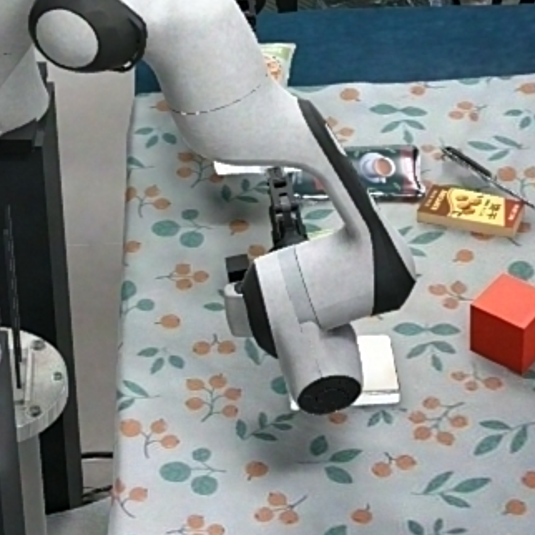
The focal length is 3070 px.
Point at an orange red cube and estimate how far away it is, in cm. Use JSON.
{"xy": [507, 341], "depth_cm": 346.9}
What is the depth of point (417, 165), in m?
3.799
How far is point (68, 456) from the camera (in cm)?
420.6
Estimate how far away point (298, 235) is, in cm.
339.5
